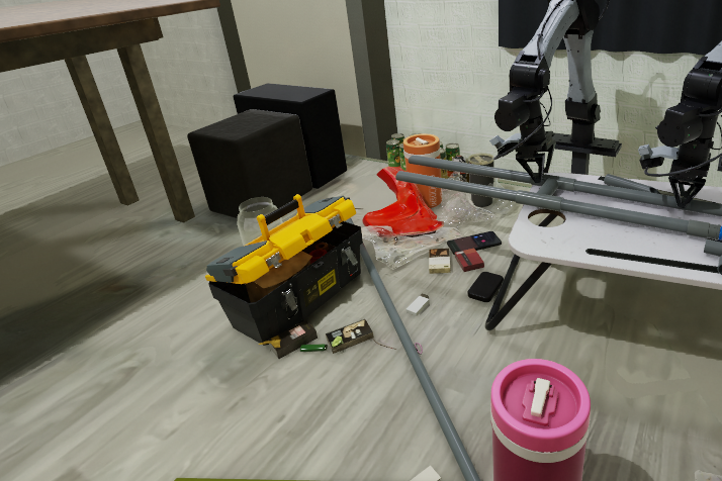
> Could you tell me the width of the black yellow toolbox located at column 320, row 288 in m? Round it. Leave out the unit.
0.3
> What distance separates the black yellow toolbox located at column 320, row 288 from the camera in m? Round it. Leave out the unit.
1.2
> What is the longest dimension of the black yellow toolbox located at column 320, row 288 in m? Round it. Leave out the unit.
0.4
